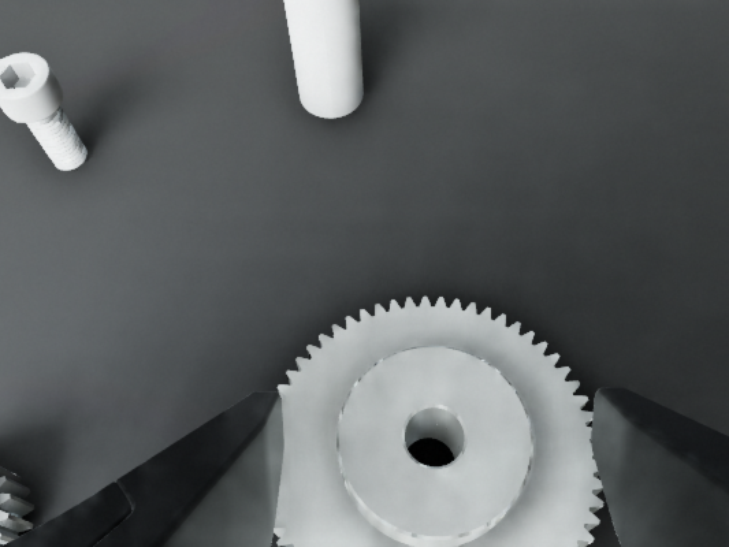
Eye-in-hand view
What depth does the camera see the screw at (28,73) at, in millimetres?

Estimated at 157 mm.

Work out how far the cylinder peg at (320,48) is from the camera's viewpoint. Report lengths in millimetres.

It's roughly 159 mm from the lens.

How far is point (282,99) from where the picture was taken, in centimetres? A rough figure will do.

It's about 18 cm away.

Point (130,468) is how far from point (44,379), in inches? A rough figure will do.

It comes to 1 in.

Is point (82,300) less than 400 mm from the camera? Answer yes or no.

Yes.

